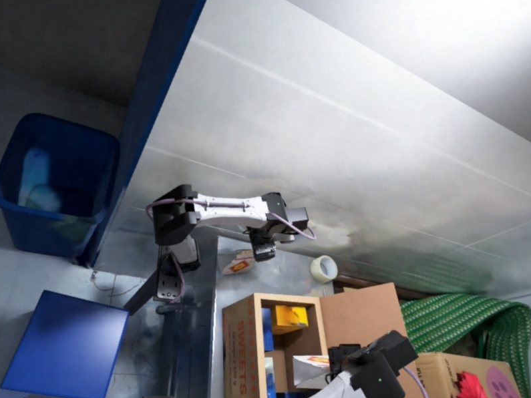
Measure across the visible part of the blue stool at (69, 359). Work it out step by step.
Real size: about 26.8 cm
Opposite edges: (18, 345), (112, 372)
Apparent size = sqrt((112 - 18)^2 + (372 - 345)^2) = 98 px
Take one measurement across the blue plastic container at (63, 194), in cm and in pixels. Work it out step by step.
Real size: about 58.8 cm
Opposite edges: (33, 253), (72, 121)
Apparent size = sqrt((72 - 33)^2 + (253 - 121)^2) = 138 px
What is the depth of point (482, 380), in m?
0.980
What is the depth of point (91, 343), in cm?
100.8
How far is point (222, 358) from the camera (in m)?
1.007
